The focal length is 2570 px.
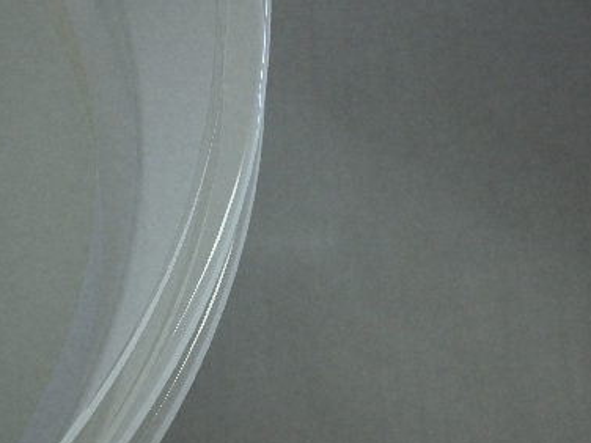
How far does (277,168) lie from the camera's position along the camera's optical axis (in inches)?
17.91

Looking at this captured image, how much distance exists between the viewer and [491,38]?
46.9 centimetres

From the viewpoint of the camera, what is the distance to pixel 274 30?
469mm

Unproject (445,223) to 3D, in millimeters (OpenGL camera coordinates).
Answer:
(26, 0, -451)

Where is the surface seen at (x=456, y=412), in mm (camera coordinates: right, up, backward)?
(27, -32, -434)

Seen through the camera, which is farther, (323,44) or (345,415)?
(323,44)

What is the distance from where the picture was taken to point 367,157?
17.98 inches

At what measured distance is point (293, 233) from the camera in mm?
449

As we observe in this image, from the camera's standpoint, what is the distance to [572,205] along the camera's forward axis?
453mm

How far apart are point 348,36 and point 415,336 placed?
0.061m

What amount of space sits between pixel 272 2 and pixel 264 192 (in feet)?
0.131

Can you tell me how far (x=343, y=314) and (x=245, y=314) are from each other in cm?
1.7

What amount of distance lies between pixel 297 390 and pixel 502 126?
6.4 centimetres

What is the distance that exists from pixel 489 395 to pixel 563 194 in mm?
42

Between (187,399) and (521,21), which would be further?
(521,21)

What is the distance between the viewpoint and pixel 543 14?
1.548ft

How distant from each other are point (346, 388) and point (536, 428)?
3.3 centimetres

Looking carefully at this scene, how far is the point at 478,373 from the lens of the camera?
1.435ft

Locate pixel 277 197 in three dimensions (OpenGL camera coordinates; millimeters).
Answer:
(-3, 4, -452)

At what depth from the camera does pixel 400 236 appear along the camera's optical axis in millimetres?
449
